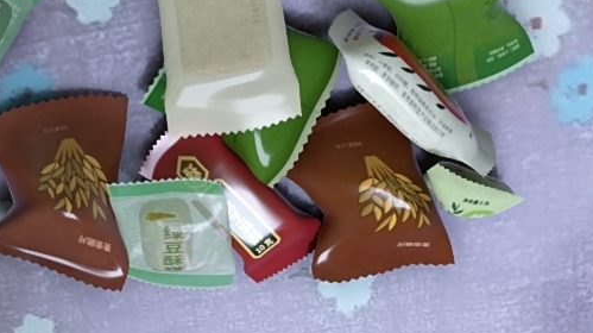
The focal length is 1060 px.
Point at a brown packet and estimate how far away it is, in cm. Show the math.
Pixel: (87, 137)
Opposite edges: (54, 99), (54, 269)
Size in pixels = 269 - 99 = 170 px
Real size ≈ 6.0 cm
Distance from the camera = focal length × real size / size in pixels = 1060 × 6.0 / 170 = 37.4 cm
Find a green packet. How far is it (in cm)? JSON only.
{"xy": [461, 0], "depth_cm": 35.1}
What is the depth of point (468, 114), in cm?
38.5
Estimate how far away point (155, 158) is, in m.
0.379
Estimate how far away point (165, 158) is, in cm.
37.9
